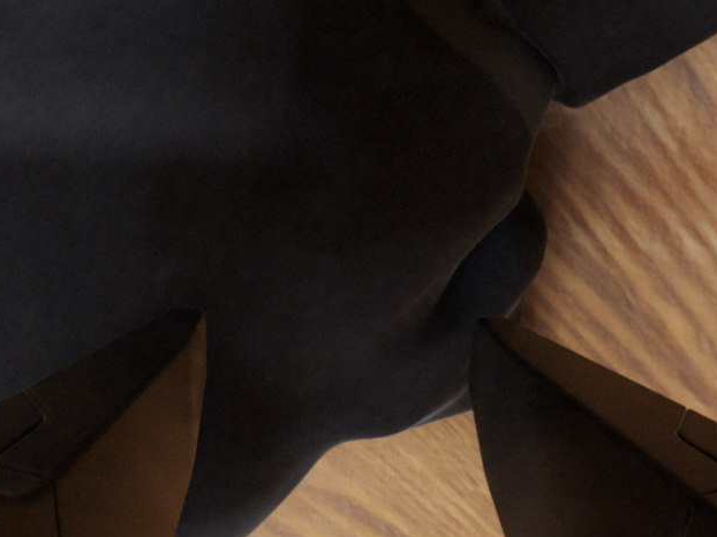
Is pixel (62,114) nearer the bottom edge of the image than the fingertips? Nope.
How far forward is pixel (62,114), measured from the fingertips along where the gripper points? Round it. Pixel (62,114) is 3 cm ahead.
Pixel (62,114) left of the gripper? yep
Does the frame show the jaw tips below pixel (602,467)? Nope.
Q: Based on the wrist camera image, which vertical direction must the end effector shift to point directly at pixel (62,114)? Shift up.
